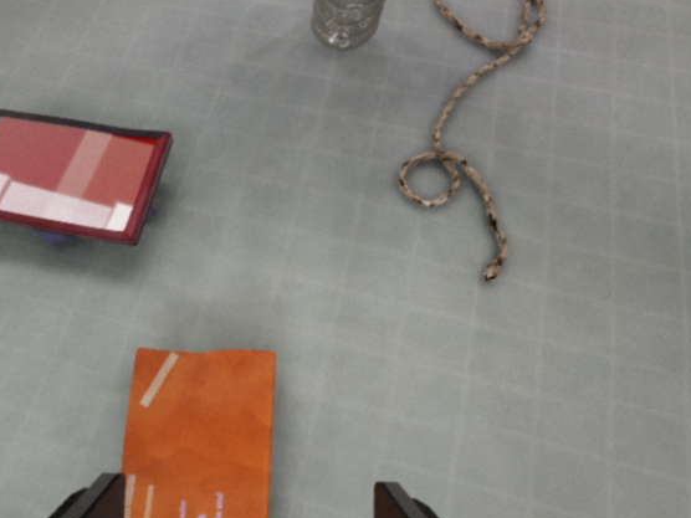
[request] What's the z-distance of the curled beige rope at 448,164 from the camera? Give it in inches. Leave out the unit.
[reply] 13.8
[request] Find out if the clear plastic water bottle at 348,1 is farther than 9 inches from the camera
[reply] yes
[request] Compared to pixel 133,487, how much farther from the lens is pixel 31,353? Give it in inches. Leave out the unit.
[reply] 2.0
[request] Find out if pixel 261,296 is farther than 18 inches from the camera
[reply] no
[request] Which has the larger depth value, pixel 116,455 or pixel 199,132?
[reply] pixel 199,132
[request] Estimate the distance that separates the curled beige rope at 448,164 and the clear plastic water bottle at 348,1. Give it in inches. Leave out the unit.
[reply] 5.9
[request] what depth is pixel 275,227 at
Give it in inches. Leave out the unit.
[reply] 12.0
